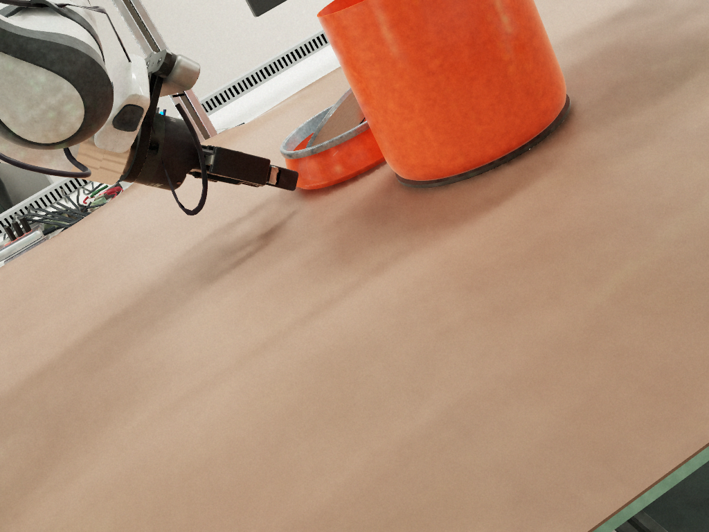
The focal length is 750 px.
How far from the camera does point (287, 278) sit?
25.99 inches

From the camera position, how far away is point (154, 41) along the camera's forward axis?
1.275 metres

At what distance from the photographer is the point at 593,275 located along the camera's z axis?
0.442m

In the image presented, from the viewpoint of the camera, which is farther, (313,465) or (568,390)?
(313,465)

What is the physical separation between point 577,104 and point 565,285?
11.80 inches

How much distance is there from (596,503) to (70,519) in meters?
0.342

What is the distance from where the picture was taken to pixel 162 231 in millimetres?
1006

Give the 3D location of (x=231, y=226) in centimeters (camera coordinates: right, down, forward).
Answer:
(-14.3, -4.6, 87.4)

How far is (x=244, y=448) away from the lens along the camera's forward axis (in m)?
0.460

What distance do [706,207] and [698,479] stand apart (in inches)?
35.66

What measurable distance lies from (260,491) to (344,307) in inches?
7.00

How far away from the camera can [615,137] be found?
1.931ft

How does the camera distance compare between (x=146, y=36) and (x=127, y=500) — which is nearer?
(x=127, y=500)

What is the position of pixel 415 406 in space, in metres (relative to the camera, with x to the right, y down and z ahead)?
(0.034, 0.078, 0.415)

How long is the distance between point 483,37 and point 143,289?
45.5 cm

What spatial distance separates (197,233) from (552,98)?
0.462 meters

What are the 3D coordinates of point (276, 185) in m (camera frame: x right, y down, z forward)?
(-0.083, -0.085, 0.796)

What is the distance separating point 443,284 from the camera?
51.8cm

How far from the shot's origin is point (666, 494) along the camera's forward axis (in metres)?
1.202

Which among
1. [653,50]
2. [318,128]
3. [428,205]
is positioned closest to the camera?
[428,205]

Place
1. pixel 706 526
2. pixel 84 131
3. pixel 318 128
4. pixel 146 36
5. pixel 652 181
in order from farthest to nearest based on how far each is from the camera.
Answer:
pixel 146 36
pixel 706 526
pixel 318 128
pixel 84 131
pixel 652 181

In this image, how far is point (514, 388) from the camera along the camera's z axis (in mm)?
388

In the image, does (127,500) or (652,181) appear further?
(652,181)
